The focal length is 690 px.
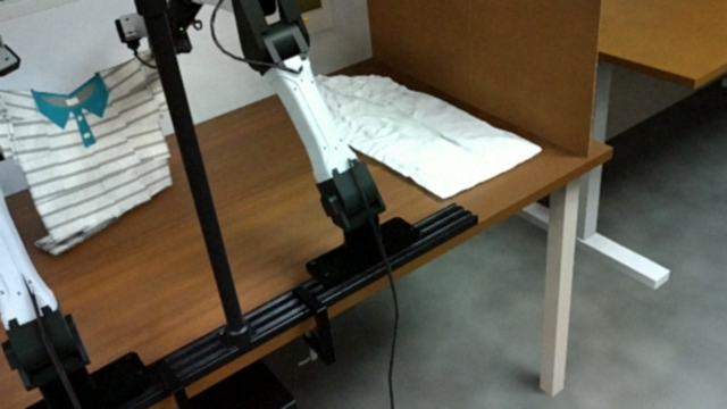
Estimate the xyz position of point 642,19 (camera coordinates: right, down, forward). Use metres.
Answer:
(0.805, -0.533, 2.000)

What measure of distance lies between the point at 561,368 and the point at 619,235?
2.431 ft

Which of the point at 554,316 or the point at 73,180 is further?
the point at 554,316

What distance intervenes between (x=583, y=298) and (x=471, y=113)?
822 millimetres

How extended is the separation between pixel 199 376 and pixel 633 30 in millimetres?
1551

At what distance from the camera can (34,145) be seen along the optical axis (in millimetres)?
1310

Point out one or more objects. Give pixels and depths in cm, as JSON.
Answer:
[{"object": "white cloth", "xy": [426, 123], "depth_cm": 159.4}, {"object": "striped shirt", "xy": [90, 172], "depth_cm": 137.8}]

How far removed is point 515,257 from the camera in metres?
2.324

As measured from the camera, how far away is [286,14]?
1.075 metres

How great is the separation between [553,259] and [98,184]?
1.005 m

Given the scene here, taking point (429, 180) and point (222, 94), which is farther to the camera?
point (222, 94)

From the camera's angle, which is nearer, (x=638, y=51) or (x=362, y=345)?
(x=638, y=51)

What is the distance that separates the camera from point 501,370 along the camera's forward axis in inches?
75.74

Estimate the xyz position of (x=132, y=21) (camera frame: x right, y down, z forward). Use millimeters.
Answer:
(-437, -347, 1310)

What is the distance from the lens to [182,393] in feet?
3.181

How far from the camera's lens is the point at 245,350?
3.452 ft

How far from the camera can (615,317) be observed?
2046mm

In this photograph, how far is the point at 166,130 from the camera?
1701mm
